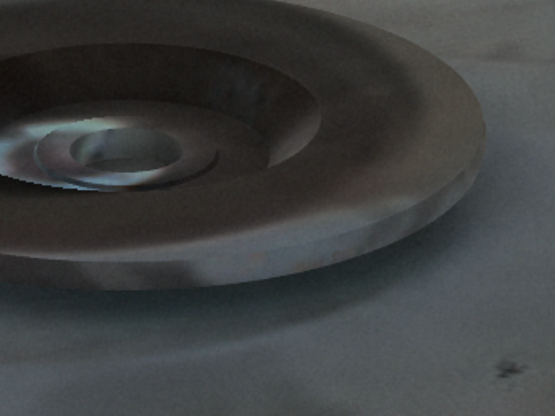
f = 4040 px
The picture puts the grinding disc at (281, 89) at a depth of 57.2 centimeters.
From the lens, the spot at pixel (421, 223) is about 53.4 centimeters away.
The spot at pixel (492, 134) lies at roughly 58.1 centimeters from the camera.
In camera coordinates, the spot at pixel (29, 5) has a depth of 59.8 centimeters.
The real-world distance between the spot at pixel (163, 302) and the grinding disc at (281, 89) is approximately 5.6 centimeters.
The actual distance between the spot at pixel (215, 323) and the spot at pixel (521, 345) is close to 4.0 centimeters.
